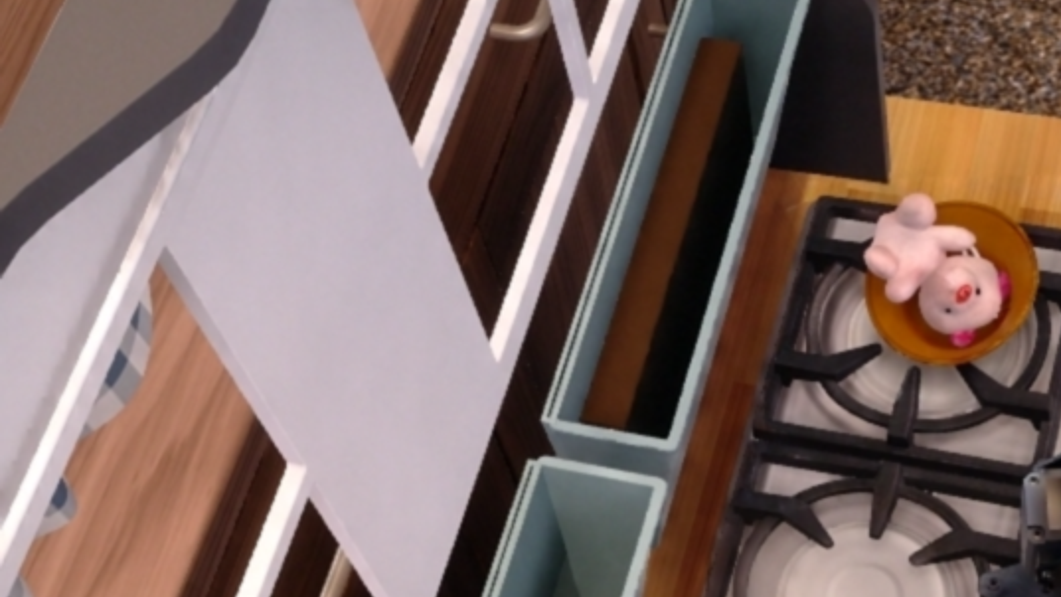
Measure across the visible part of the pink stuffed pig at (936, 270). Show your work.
True size ≈ 6.9 cm
Opposite edges: (877, 221), (993, 318)
Size in the image = √((993 - 877)² + (318 - 221)²) = 151 px
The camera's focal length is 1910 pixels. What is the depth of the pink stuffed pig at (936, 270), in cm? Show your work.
Depth = focal length × true size / size in the image = 1910 × 6.9 / 151 = 87.3 cm
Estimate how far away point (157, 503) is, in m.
0.78
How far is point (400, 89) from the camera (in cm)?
88.0
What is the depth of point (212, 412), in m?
0.79
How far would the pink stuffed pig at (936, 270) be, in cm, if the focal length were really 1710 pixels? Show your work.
Depth = focal length × true size / size in the image = 1710 × 6.9 / 151 = 78.1 cm
